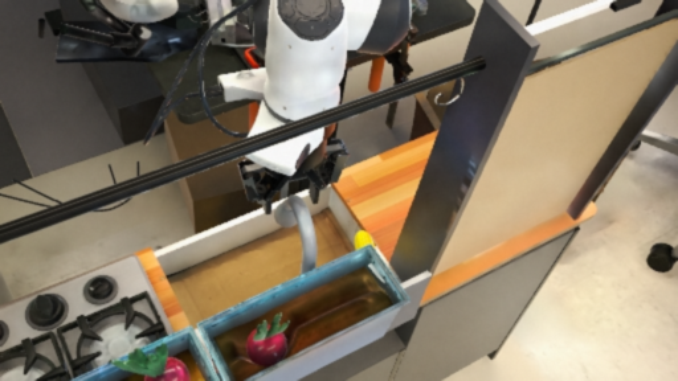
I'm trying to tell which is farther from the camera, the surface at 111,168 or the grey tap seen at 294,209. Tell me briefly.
Probably the surface at 111,168.
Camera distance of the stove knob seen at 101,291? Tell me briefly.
1.08 m or so.
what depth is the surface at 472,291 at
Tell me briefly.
1.24 m or so.
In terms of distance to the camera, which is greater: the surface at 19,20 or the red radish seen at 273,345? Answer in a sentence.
The surface at 19,20 is further.
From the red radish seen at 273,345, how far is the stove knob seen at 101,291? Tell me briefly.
roughly 0.32 m
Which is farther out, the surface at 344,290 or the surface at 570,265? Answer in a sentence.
It would be the surface at 570,265.
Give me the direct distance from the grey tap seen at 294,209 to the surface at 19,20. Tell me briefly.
Roughly 1.62 m.
